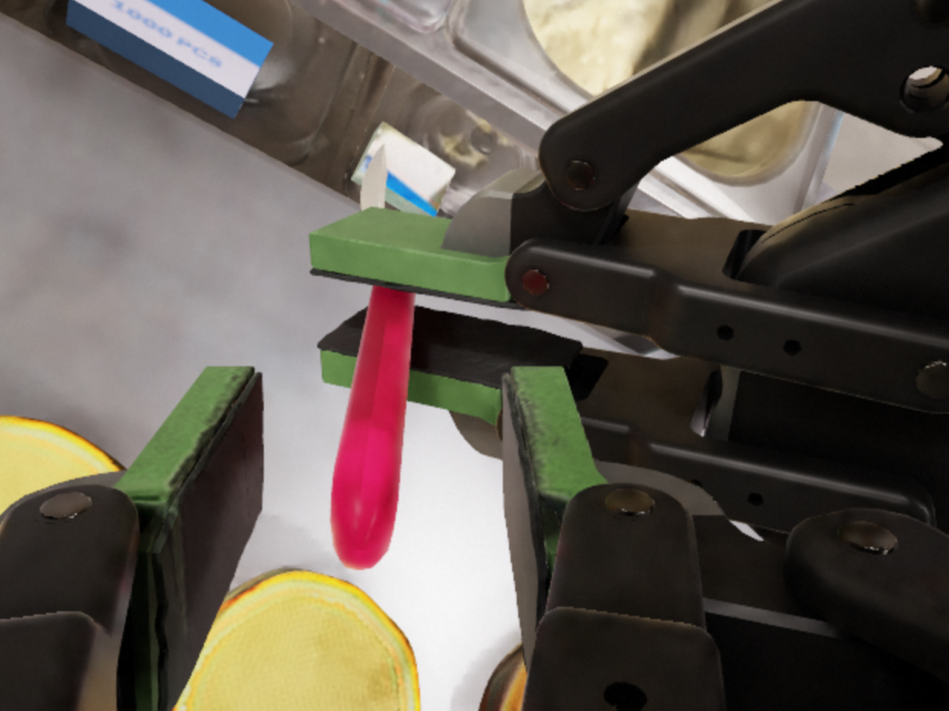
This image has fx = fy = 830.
Q: For this frame, decide whether the end effector is aligned with pixel column 201, row 13 to within 5 centimetres.
A: no
Q: remaining gripper advance to pixel column 454, row 51? Use a full sentence.
A: The fingertips would come level with pixel column 454, row 51 after a forward move of 18.8 centimetres.
Q: Is pixel column 454, row 51 sitting left or right of the fingertips? Use a full sentence.
A: To reach pixel column 454, row 51, the hand has to go right.
Q: Does the TCP fall short of pixel column 201, row 13 after 13 centimetres along its heading?
A: yes
Q: wrist camera vertical offset from the gripper's centerline to pixel column 454, row 51
Use a full sentence.
A: In the gripper frame, pixel column 454, row 51's up/down displacement from the approach line is 5.8 centimetres up.
